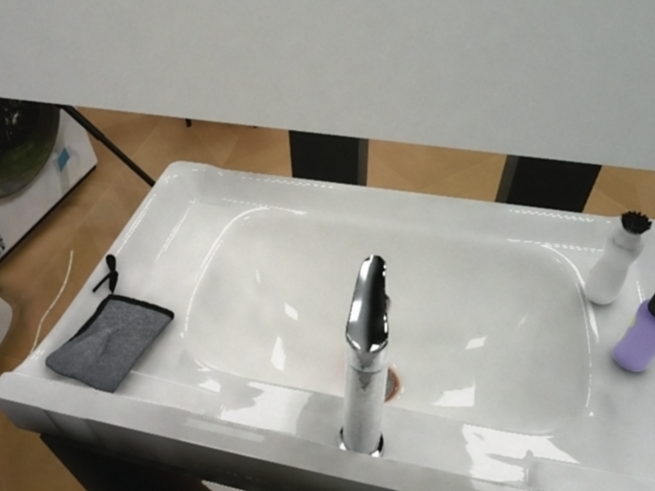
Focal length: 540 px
<question>How far from the tap lever @ <373, 324> is the white bottle @ <621, 242>?
(A) 106.5 centimetres
(B) 181.5 centimetres
(C) 62.5 centimetres
(D) 36.7 centimetres</question>
<answer>D</answer>
<question>I want to know how far the shampoo bottle @ <642, 353> is from the camera.
(A) 64.2 centimetres
(B) 93.8 centimetres</question>
<answer>A</answer>
<question>What's the distance from my viewpoint to the spot at <350, 191>?
(A) 123.1 centimetres
(B) 87.0 centimetres</question>
<answer>B</answer>
